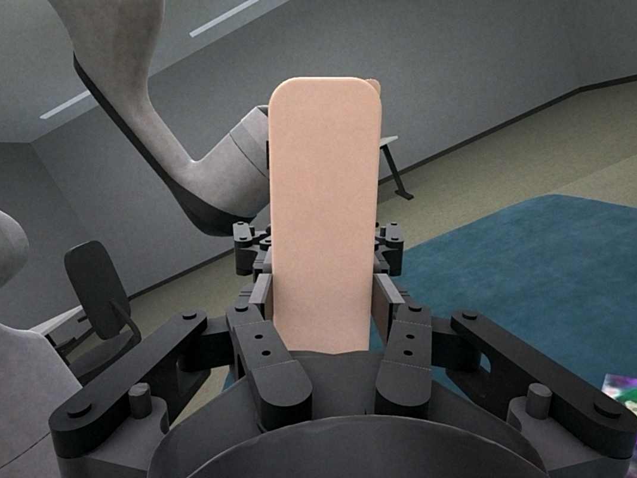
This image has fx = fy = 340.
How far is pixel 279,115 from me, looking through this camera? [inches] 6.0 in
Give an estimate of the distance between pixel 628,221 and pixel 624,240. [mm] 58 mm
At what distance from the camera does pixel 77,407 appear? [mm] 77 mm
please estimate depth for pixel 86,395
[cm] 8.3 cm
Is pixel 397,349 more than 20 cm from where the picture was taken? No
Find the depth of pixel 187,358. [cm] 12.1 cm
